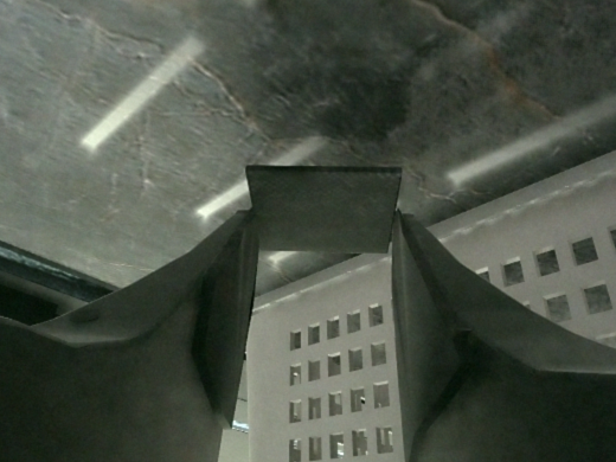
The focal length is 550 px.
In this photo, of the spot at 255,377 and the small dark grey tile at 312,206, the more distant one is the spot at 255,377.
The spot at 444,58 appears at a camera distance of 12.4 cm.
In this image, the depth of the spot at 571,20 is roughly 11.4 cm.
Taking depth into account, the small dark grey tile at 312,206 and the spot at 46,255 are 13.3 cm apart.
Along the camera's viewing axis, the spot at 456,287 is 9.4 cm out.
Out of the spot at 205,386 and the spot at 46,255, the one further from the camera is the spot at 46,255.
